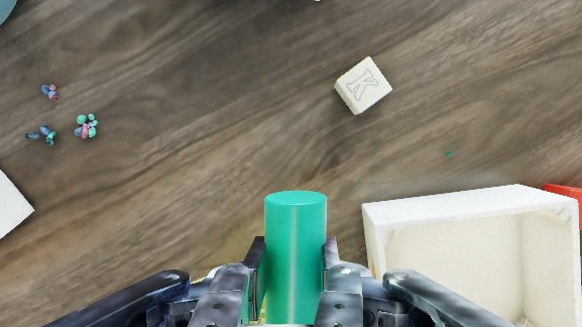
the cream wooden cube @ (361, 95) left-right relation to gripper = right
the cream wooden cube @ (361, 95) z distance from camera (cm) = 23.6
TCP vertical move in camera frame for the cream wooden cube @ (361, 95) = up
